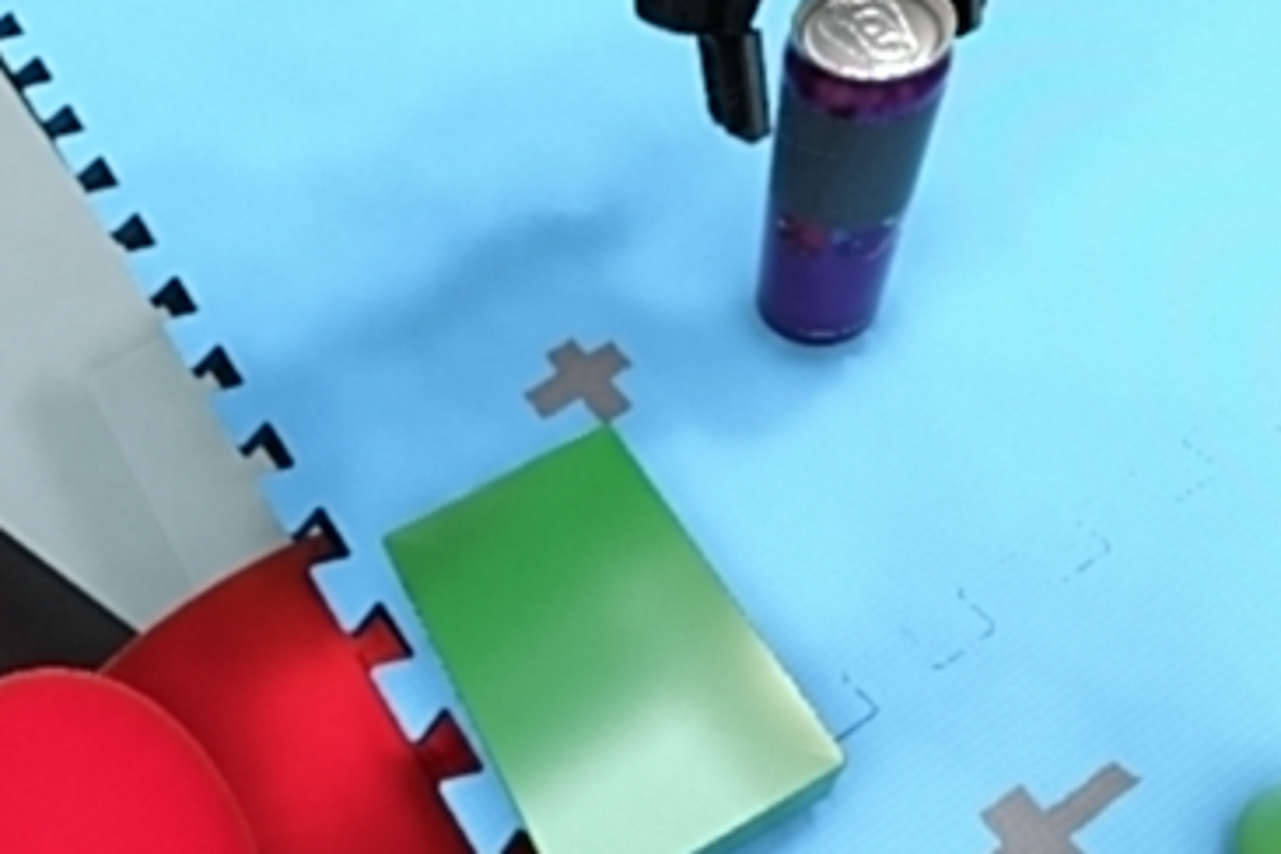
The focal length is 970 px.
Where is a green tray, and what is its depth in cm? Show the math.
Pixel: (547, 659)
Edges: (480, 739), (741, 606)
Apparent size = √((741 - 480)² + (739 - 606)²) = 293 px
Actual size ≈ 10.3 cm
Depth = focal length × actual size / apparent size = 970 × 10.3 / 293 = 34.1 cm
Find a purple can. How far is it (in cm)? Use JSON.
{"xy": [827, 211], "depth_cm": 36.9}
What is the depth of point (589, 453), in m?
0.383
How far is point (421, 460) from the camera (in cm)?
44.3
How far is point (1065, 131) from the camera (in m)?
0.490
